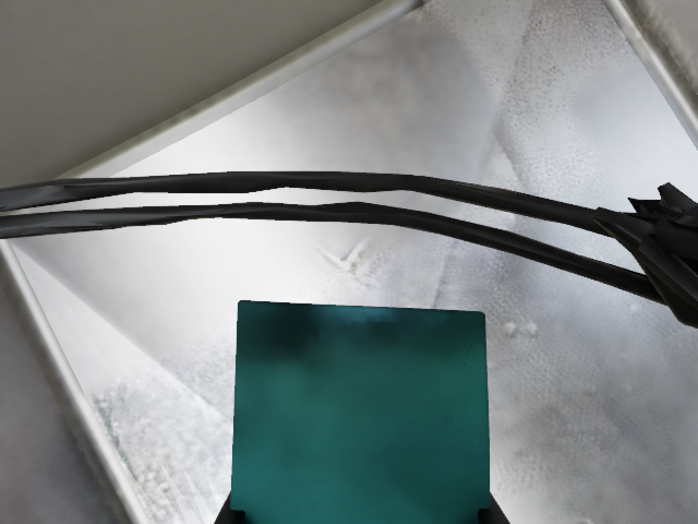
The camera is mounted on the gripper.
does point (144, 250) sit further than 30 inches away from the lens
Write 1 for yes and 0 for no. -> 0
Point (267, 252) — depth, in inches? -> 10.5
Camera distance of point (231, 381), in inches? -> 10.4
